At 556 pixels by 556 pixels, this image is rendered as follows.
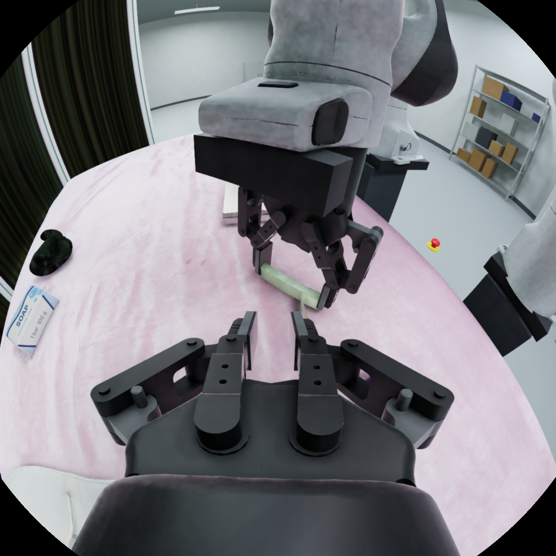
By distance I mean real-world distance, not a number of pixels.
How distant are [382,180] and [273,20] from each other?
548mm

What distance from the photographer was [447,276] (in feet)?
4.132

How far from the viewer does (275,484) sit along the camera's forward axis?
0.82 inches

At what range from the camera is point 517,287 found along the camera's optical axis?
23.5 cm

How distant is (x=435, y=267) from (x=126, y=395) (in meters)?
1.651

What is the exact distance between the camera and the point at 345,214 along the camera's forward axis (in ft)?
0.557

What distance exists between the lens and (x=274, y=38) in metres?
0.093

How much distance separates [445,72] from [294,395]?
25.9 cm

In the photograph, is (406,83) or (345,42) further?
(406,83)

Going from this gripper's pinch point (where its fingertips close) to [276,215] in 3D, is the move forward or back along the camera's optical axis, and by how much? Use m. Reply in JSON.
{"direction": "forward", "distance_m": 0.047}

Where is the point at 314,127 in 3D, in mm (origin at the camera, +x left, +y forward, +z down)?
(-15, 83, -62)

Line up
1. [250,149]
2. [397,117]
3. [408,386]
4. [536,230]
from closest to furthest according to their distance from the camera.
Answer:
[408,386], [250,149], [536,230], [397,117]

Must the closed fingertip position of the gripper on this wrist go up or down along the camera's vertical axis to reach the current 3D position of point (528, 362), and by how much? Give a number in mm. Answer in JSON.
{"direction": "down", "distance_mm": 512}

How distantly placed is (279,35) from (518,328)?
1.578 ft

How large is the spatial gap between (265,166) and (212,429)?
10.7 centimetres

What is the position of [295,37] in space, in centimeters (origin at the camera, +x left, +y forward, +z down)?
(-1.0, 8.1, -13.3)

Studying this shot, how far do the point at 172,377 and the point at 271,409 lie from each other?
46 millimetres

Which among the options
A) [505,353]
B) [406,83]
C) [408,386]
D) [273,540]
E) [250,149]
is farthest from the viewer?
[505,353]

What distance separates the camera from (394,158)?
0.488 m

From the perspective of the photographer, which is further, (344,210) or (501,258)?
(501,258)

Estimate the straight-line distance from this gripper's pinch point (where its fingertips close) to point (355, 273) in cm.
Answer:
8.6

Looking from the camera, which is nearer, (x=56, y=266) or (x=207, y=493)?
(x=207, y=493)

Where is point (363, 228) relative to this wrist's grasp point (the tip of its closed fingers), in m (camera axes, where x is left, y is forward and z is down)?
(-0.071, 0.027, -0.072)

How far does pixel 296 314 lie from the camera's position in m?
0.144

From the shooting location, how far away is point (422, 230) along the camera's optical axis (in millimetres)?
1547

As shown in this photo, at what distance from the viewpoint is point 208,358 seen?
100mm

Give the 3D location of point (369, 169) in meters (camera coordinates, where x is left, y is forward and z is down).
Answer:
(-0.228, 0.512, -0.270)
